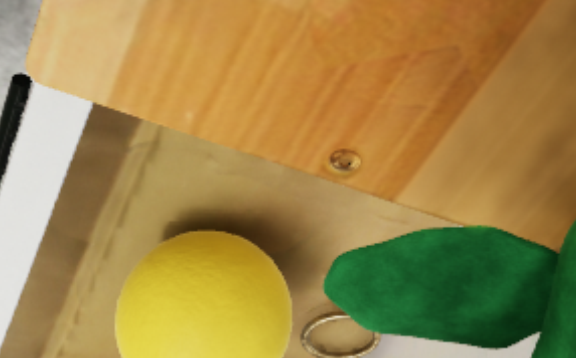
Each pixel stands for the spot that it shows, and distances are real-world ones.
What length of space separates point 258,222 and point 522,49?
0.199m

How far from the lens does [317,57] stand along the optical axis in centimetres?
16.7

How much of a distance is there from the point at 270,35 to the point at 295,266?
0.708 ft

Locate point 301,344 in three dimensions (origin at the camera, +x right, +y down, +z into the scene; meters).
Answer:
(0.006, 0.073, 0.411)

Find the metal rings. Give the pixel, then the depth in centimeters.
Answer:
(359, 352), 40.7 centimeters

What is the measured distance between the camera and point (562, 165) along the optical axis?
183 mm

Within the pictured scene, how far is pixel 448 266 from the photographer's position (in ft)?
0.408

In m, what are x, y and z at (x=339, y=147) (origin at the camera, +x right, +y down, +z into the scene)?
(0.010, -0.006, 0.183)

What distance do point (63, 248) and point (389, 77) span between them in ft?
0.747

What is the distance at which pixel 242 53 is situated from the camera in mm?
167

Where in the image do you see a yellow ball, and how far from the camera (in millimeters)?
[206, 286], 313 millimeters

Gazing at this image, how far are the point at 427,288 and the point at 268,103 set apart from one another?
0.061m

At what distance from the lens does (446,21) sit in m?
0.159

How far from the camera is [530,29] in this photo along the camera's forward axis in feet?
0.521

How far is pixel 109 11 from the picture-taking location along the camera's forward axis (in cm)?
16.3

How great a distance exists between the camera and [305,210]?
344mm
